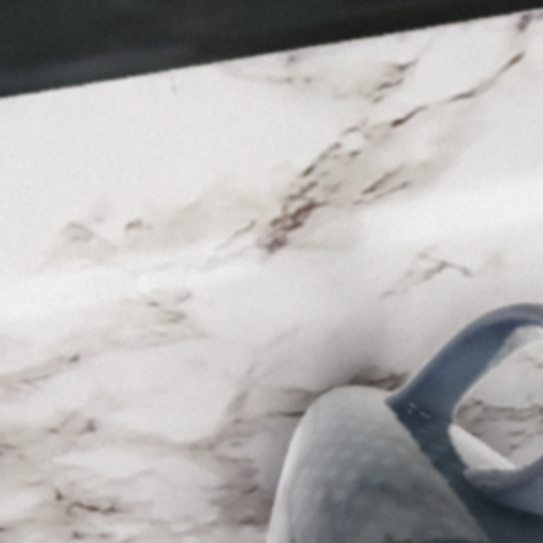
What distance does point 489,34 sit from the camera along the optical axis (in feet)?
0.43

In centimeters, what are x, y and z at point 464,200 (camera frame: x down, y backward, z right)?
(-1.8, -13.9, 5.1)

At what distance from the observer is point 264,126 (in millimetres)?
132

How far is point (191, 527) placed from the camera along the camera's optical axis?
0.16 metres

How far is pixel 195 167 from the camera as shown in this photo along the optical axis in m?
0.13

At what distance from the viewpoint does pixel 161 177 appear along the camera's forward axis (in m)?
0.13

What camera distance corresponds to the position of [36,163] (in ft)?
0.43

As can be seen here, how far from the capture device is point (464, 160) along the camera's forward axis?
13.7 cm

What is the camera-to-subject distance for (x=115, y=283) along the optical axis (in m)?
0.14

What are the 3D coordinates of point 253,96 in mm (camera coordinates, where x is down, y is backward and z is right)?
(-43, -130, -5)

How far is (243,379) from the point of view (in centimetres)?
14.7

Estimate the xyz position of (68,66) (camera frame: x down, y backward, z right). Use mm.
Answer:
(-54, -137, -55)
